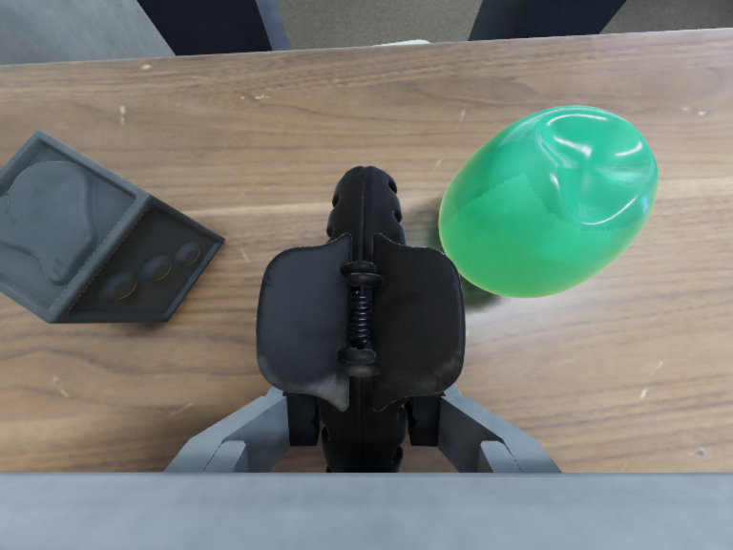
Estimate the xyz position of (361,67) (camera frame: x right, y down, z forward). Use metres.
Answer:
(-0.003, -0.133, 0.166)

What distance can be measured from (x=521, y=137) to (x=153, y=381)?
7.50 inches

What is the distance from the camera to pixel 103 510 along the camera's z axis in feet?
0.123

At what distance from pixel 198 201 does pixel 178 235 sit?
4.3 cm

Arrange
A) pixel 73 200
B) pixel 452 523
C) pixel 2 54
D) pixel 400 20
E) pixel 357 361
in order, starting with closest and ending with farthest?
pixel 452 523 < pixel 357 361 < pixel 73 200 < pixel 2 54 < pixel 400 20

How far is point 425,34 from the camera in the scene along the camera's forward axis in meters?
1.213

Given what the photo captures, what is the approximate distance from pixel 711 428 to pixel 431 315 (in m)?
0.186

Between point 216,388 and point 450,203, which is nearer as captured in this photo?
point 450,203

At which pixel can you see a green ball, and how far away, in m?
(562, 203), 0.071 m

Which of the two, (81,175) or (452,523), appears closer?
(452,523)

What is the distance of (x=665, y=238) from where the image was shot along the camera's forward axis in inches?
5.83

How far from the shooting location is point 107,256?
91 mm

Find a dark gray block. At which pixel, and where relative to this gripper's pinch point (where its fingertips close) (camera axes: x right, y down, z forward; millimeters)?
[69, 206], offset (-105, -65, -4)

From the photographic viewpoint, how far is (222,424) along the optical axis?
0.064m

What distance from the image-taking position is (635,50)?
171 millimetres

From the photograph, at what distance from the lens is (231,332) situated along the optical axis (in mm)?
137

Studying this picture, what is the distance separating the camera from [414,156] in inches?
6.13

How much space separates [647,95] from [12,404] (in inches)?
15.74

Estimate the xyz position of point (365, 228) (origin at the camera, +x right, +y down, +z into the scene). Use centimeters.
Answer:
(0.0, -1.4, 7.7)
